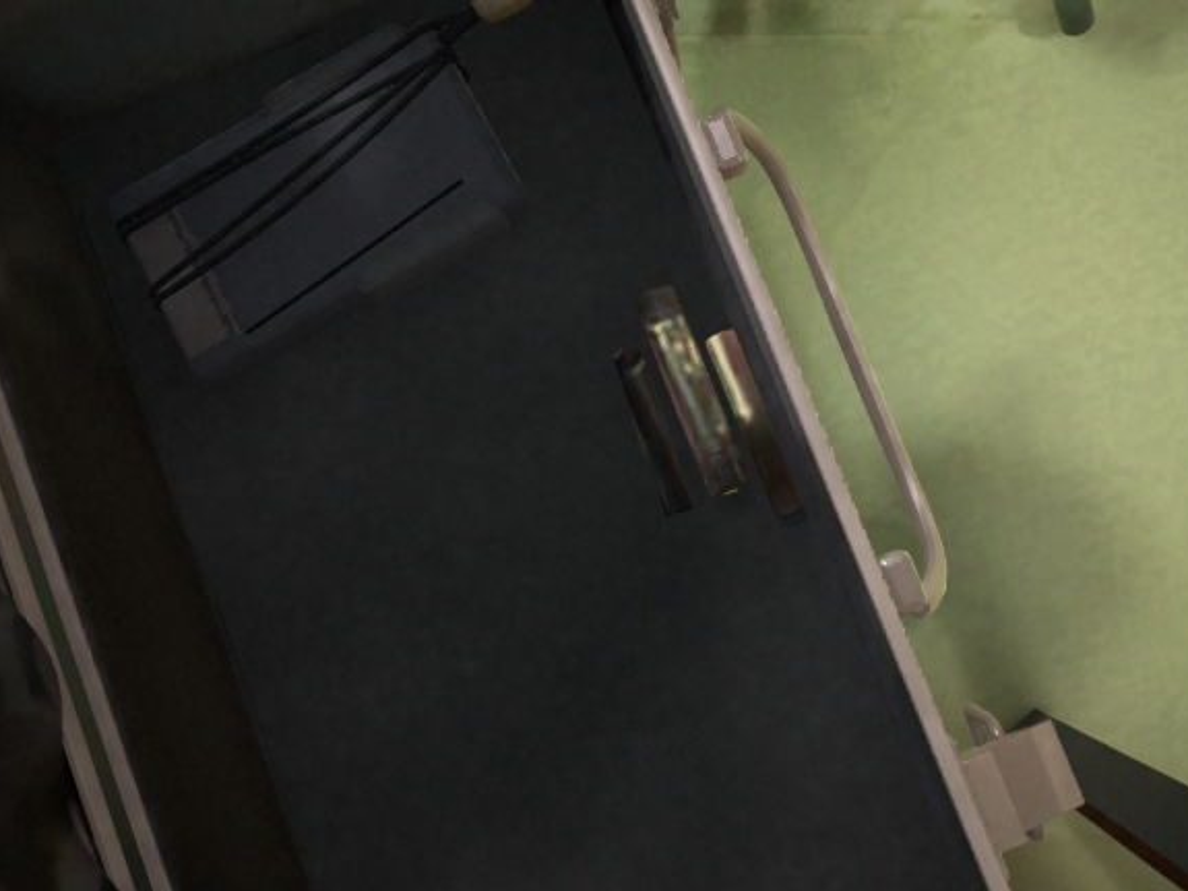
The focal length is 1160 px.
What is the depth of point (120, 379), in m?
0.274
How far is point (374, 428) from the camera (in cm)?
28.0
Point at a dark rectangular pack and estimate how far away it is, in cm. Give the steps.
Location: (240, 242)
Edges: (299, 76), (417, 286)
Apparent size = √((417 − 299)² + (286 − 76)²) = 241 px
Real size ≈ 5.6 cm
Distance = focal length × real size ÷ apparent size = 1160 × 5.6 ÷ 241 = 27.0 cm
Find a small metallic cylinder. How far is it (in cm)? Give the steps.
Location: (662, 306)
Edges: (651, 289), (731, 491)
Apparent size = √((731 − 651)² + (491 − 289)²) = 217 px
Real size ≈ 5.0 cm
Distance = focal length × real size ÷ apparent size = 1160 × 5.0 ÷ 217 = 26.7 cm
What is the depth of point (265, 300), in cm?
26.9
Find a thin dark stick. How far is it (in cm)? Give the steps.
Location: (649, 433)
Edges: (625, 349), (679, 512)
Apparent size = √((679 − 625)² + (512 − 349)²) = 172 px
Real size ≈ 4.0 cm
Distance = focal length × real size ÷ apparent size = 1160 × 4.0 ÷ 172 = 27.0 cm
